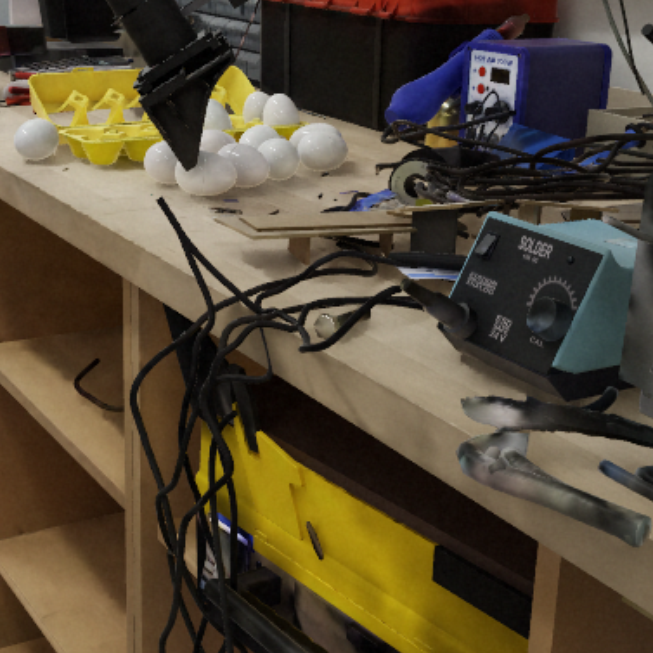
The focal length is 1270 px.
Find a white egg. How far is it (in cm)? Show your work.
Position in the image: (28, 139)
Endpoints: (14, 138), (58, 138)
Size in the image = 58 − 14 = 44 px
Physical size ≈ 5.0 cm
Distance = focal length × physical size ÷ size in the image = 1270 × 5.0 ÷ 44 = 144.3 cm
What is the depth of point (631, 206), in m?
1.21
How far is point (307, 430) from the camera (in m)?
1.00
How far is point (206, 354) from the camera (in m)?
1.03
